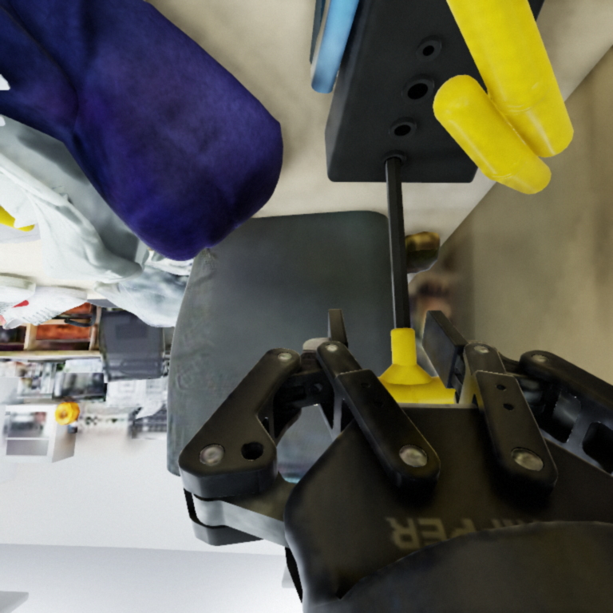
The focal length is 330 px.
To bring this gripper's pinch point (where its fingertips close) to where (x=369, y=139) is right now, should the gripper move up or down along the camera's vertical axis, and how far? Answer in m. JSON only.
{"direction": "up", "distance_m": 0.114}

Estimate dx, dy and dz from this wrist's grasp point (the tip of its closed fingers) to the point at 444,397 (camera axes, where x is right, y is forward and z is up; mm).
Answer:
(37, 9, -41)

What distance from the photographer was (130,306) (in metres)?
0.592

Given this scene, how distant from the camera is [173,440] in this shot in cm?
37.3

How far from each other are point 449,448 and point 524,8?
0.100m

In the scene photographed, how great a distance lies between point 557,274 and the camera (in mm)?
237

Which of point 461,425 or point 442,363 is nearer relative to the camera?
point 461,425

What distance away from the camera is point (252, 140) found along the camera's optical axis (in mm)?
212

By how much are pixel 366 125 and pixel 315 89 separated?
36mm

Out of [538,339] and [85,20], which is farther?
[538,339]

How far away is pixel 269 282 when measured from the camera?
38.1cm

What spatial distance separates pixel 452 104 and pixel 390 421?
0.082 m

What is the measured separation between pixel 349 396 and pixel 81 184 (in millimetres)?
194

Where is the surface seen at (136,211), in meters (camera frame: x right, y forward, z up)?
(-0.097, 0.187, 0.054)

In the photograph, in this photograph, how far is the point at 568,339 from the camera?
22.6cm

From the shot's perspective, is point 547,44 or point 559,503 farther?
point 547,44

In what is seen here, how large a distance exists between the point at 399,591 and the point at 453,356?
0.348 feet

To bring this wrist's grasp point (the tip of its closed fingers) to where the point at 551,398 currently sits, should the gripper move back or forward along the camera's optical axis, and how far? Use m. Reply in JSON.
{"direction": "back", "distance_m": 0.050}

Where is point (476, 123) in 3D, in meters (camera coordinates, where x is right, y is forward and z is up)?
(0.045, 0.087, 0.049)

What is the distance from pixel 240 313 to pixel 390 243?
21.8 cm

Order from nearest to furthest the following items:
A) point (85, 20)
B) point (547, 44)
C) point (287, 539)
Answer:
point (287, 539) < point (85, 20) < point (547, 44)

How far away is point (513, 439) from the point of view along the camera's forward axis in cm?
7.9

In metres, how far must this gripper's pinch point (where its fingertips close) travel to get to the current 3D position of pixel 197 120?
0.152

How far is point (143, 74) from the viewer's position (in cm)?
15.9

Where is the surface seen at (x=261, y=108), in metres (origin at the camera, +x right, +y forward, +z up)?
(-0.029, 0.212, 0.129)

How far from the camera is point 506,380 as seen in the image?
3.96 inches

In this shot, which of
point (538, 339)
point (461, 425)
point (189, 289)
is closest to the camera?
point (461, 425)
